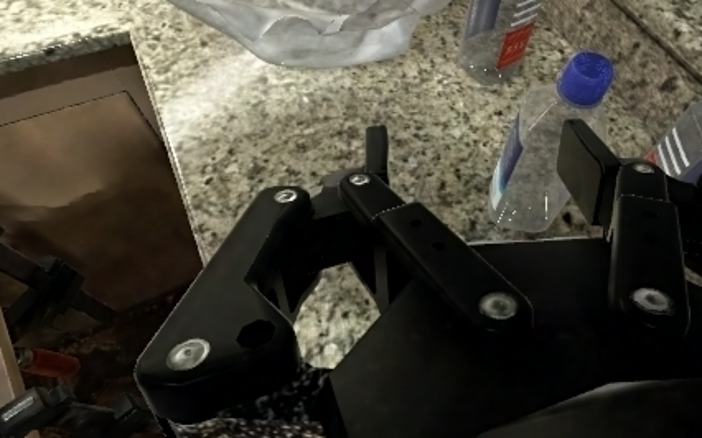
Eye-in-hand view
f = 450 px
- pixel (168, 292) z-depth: 46.2 inches
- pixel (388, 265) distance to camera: 3.9 inches
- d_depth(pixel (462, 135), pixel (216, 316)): 14.9 inches
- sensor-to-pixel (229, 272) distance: 3.6 inches
